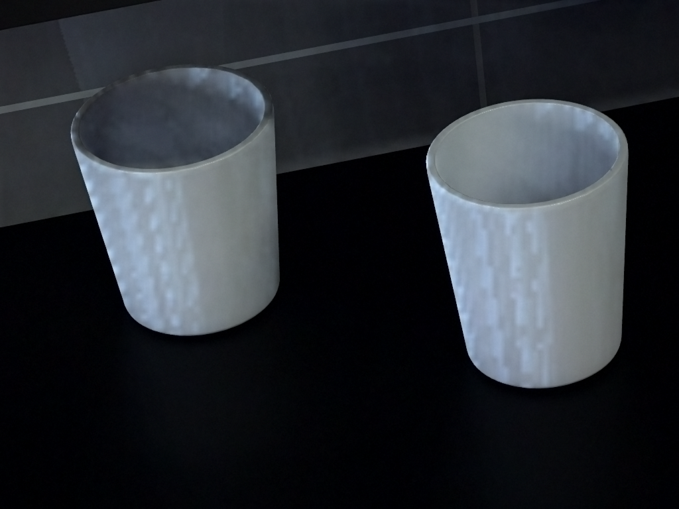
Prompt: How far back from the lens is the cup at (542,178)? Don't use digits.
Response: One thousand one hundred seventy-one millimetres

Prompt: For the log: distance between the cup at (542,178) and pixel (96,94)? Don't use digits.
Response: Two hundred five millimetres

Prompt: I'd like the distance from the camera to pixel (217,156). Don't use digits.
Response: One thousand one hundred fifty-six millimetres

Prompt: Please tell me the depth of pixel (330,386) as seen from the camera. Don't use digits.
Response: One thousand one hundred seventy-two millimetres

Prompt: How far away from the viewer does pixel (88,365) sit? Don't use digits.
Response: One thousand two hundred five millimetres

